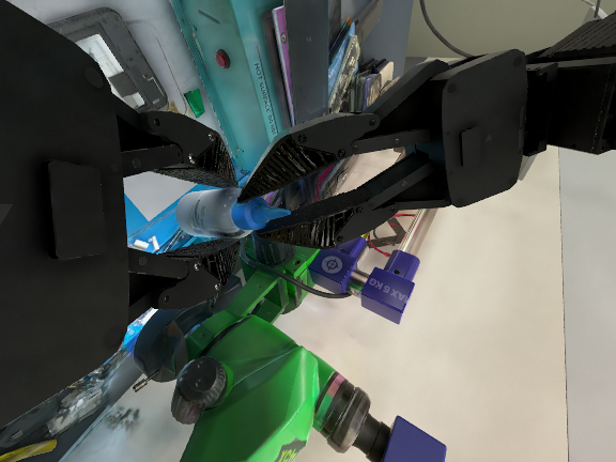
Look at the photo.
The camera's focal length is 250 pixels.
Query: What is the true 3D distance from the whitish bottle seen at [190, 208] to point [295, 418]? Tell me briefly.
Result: 172 mm
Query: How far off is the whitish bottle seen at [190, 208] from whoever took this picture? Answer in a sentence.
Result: Its depth is about 194 mm.
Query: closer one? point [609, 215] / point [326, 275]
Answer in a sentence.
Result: I'd say point [326, 275].
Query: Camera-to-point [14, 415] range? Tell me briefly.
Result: Close to 50 mm.
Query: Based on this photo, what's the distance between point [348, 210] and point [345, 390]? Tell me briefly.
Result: Around 160 mm, point to point.
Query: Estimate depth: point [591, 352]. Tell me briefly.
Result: Looks like 313 mm.
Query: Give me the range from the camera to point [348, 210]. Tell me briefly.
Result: About 166 mm from the camera.
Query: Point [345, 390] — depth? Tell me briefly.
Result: Estimated at 217 mm.
